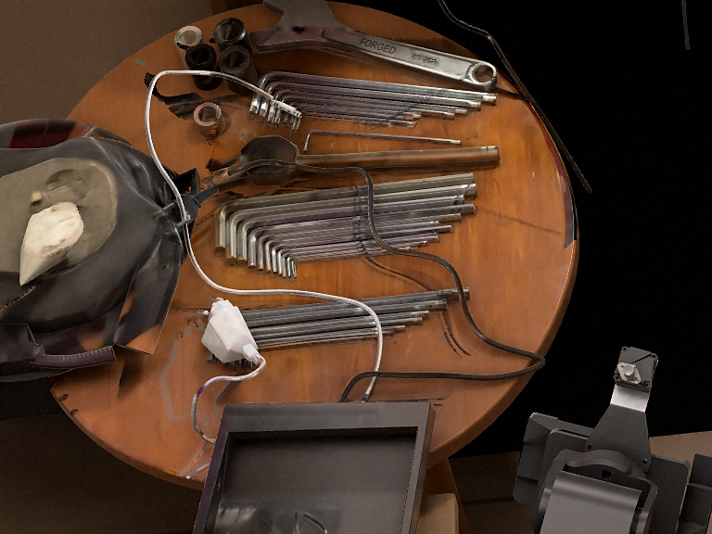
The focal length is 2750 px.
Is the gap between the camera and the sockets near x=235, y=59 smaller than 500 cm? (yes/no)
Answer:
Yes
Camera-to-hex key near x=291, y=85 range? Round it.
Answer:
Roughly 251 cm
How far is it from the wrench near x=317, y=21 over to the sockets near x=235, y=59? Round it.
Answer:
Roughly 9 cm
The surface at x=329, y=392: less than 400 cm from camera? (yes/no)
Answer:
Yes
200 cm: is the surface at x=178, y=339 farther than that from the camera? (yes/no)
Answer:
Yes
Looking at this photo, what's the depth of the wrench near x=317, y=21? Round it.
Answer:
Roughly 254 cm
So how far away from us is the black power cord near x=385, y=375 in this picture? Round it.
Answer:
Roughly 234 cm
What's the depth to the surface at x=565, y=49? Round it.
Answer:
Roughly 294 cm
